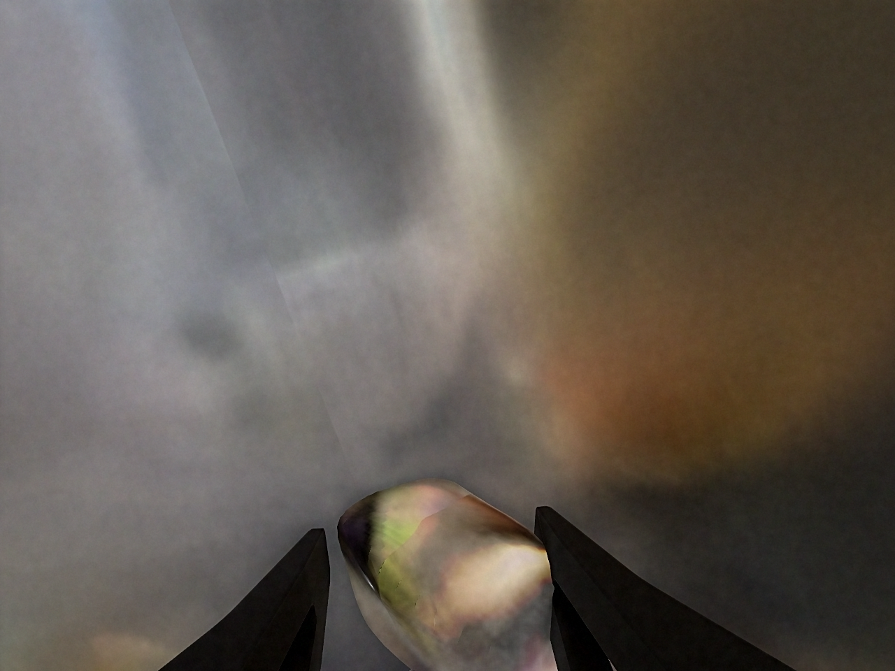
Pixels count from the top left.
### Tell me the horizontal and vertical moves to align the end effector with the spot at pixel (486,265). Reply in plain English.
1.2 cm to the right and 6.0 cm up.

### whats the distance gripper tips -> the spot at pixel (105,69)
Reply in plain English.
approx 10.9 cm

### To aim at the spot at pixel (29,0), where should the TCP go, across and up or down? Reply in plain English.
Shift it 6.2 cm to the left and 10.3 cm up.

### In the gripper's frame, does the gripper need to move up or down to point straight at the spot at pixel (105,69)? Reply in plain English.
In the end effector's frame, the vertical direction toward the spot at pixel (105,69) is up.

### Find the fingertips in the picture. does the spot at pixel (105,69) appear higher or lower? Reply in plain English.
The spot at pixel (105,69) is higher in the picture.

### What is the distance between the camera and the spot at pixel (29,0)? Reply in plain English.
7.5 cm from the camera.

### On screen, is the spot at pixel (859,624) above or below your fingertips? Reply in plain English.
The spot at pixel (859,624) appears below the fingertips in the photo.

